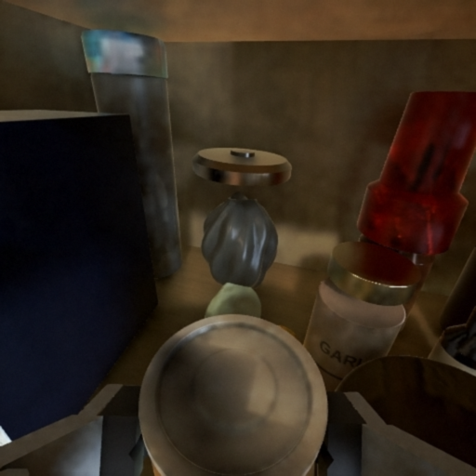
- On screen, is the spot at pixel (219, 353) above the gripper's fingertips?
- Yes.
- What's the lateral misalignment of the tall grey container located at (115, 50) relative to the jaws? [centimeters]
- 8.6 cm to the left.
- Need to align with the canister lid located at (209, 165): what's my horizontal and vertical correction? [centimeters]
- 1.8 cm to the left, 11.0 cm up.
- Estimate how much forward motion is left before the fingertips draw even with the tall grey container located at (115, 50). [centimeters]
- 9.8 cm.
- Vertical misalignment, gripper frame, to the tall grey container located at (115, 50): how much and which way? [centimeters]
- 19.3 cm up.
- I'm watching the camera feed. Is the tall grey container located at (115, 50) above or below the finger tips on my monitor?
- Above.
